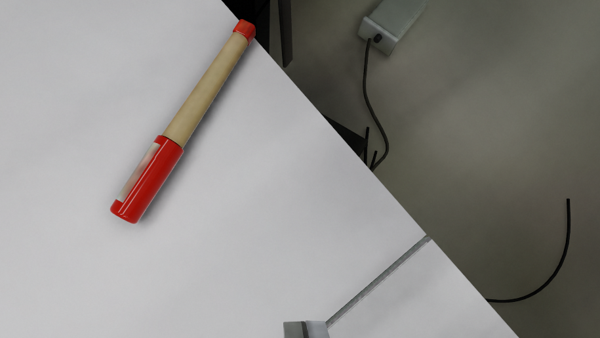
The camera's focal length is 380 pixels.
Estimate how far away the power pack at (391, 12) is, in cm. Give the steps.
Real size: about 10.9 cm
Opposite edges: (379, 3), (410, 26)
Apparent size = sqrt((410 - 379)^2 + (26 - 3)^2) = 39 px
Distance = focal length * real size / apparent size = 380 * 10.9 / 39 = 106.2 cm
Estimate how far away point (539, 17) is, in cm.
109.0
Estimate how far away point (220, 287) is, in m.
0.197
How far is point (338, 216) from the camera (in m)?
0.206
